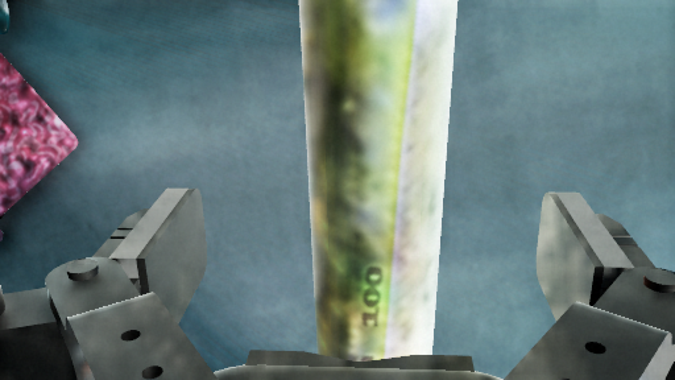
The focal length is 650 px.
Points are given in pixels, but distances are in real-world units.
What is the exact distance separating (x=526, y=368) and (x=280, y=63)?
0.692ft

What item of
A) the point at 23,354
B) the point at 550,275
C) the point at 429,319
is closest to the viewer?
the point at 23,354

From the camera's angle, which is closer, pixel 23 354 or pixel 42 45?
pixel 23 354

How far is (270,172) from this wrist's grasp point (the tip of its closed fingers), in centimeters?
12.4

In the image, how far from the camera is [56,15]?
274mm

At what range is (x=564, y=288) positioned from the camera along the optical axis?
5.06 inches

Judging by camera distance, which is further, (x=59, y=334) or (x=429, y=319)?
(x=429, y=319)

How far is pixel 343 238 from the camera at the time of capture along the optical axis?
175 millimetres

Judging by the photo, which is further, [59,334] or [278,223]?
[278,223]

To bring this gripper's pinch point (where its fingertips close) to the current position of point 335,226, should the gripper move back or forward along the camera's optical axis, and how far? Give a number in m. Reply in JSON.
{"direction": "forward", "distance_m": 0.020}

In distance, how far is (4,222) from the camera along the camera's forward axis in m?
0.282

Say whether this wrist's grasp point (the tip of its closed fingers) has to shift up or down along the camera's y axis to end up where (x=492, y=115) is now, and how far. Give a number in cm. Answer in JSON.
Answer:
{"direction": "up", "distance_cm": 3.8}

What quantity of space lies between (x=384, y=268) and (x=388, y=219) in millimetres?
16

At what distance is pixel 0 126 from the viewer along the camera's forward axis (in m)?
0.274

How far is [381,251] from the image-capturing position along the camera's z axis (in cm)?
17.4

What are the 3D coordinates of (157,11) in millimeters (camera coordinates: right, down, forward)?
(-75, -74, 271)

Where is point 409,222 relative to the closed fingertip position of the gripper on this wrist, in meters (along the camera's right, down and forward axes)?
(0.011, 0.001, 0.016)

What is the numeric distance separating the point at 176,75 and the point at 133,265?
0.557 feet

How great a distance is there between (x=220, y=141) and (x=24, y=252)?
100 millimetres

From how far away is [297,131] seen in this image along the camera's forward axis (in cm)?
27.1

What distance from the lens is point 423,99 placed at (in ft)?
0.510

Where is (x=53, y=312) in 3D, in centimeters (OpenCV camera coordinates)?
(-4.6, 2.0, 10.5)

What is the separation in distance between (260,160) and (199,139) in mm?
27

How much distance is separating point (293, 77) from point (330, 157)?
112mm

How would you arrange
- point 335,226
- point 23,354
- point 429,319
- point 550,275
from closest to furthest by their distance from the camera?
point 23,354, point 550,275, point 335,226, point 429,319

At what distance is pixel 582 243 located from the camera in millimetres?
119

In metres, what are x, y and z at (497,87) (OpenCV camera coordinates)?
(0.065, -0.041, 0.264)
